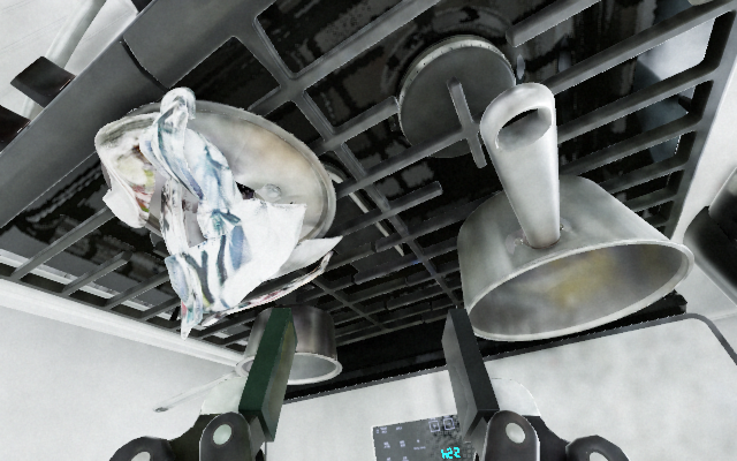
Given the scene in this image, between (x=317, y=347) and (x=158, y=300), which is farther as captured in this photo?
(x=158, y=300)

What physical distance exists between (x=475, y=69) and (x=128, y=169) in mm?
272

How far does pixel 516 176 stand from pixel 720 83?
0.23m

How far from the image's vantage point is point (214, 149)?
209 mm

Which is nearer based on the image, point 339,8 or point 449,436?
point 339,8

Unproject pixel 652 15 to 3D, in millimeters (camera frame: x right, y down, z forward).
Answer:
(214, -162, 225)

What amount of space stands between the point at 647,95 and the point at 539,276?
0.737 ft

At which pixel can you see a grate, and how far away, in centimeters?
[195, 25], 18.0 centimeters

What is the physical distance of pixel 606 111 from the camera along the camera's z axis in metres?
0.25

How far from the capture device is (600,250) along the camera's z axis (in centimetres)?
34.1

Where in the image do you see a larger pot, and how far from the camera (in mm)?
(546, 240), 217 mm

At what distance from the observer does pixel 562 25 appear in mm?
251

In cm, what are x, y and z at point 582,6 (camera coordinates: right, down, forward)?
(13.3, -14.0, 18.6)

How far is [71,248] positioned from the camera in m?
0.39

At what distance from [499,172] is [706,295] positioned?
62.8 centimetres

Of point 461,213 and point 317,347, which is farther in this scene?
point 317,347

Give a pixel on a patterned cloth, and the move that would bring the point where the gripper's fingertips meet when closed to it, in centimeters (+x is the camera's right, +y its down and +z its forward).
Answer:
[211, 244], offset (-10.8, -2.5, 7.9)

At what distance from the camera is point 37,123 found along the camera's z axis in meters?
0.23

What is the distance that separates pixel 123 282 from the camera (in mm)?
455

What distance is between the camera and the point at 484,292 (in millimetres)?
254
